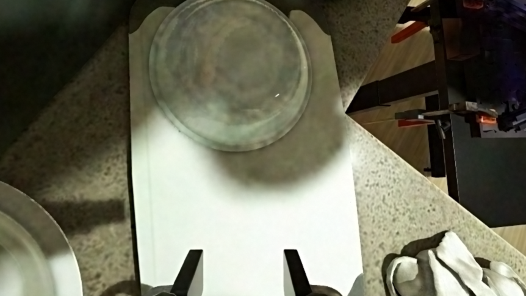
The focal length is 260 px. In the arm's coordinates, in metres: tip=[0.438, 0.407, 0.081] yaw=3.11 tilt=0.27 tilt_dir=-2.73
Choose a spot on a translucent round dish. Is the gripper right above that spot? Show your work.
Translucent round dish: pixel (224, 66)
Spot straight below the gripper: (214, 208)
Gap right in the image ≈ 0.002 m
Gap up in the image ≈ 0.136 m
Image right, in the arm's axes = (cos(yaw), sin(yaw)) = (cos(3.11), sin(3.11)) = (-1.000, 0.032)
Image up, in the arm's axes = (-sin(yaw), cos(yaw)) = (-0.032, -1.000)
Move = gap right × image right + gap up × image up = 0.002 × (-1.000, 0.032) + 0.136 × (-0.032, -1.000) = (-0.006, -0.136) m
New position = tip + move = (0.438, 0.407) + (-0.006, -0.136) = (0.432, 0.271) m
Distance to move = √((-0.006)² + (-0.136)²) = 0.136 m
Lined up (within 0.02 m)? 0.136 ≥ 0.02, so no
